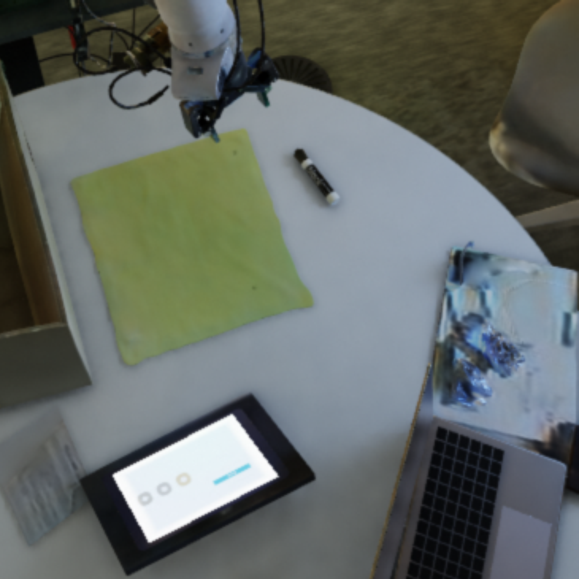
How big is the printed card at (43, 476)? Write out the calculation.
Actual size ≈ 15.7 cm
Edges: (22, 429), (63, 521)
Size in pixels = √((63 − 22)² + (521 − 429)²) = 101 px
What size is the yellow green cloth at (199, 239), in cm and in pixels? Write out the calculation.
Actual size ≈ 31.4 cm
Edges: (98, 273), (275, 214)
Size in pixels = √((275 − 98)² + (273 − 214)²) = 187 px
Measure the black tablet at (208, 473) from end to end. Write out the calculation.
Actual size ≈ 29.3 cm
Edges: (102, 528), (284, 434)
Size in pixels = √((284 − 102)² + (528 − 434)²) = 205 px
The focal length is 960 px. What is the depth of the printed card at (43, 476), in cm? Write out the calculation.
Distance from the camera = focal length × actual size / size in pixels = 960 × 15.7 / 101 = 149.2 cm
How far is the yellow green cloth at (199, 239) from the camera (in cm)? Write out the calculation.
Distance from the camera = focal length × actual size / size in pixels = 960 × 31.4 / 187 = 161.2 cm
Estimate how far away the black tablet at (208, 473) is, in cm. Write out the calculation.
Distance from the camera = focal length × actual size / size in pixels = 960 × 29.3 / 205 = 137.2 cm
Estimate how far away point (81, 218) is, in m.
1.638
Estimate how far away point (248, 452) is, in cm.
139.0
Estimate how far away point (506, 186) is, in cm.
245.2
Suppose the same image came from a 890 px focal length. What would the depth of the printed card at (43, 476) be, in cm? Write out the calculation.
Distance from the camera = focal length × actual size / size in pixels = 890 × 15.7 / 101 = 138.3 cm
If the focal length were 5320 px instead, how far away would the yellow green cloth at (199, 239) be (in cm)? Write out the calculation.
Distance from the camera = focal length × actual size / size in pixels = 5320 × 31.4 / 187 = 893.3 cm
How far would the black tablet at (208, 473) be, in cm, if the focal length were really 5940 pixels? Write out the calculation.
Distance from the camera = focal length × actual size / size in pixels = 5940 × 29.3 / 205 = 849.0 cm
